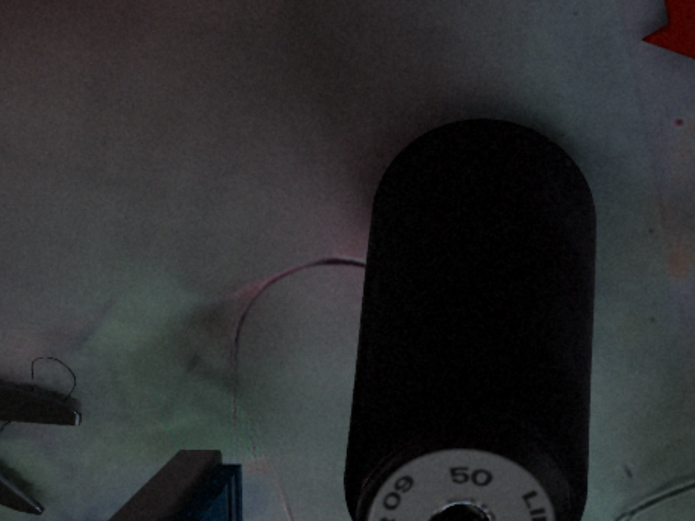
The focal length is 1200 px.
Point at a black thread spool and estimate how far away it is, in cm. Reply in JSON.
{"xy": [498, 508], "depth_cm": 17.5}
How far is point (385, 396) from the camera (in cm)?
18.2
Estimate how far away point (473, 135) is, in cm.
25.5
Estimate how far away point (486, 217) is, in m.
0.223
